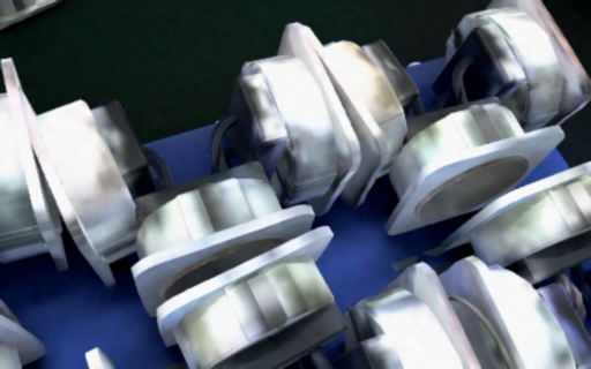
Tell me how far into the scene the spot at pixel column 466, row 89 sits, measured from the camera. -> Roughly 20.6 centimeters.
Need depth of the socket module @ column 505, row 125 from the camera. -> Roughly 17.2 centimeters.
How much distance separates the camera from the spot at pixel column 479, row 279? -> Roughly 15.1 centimeters.
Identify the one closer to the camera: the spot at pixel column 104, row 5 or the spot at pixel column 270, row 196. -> The spot at pixel column 270, row 196.
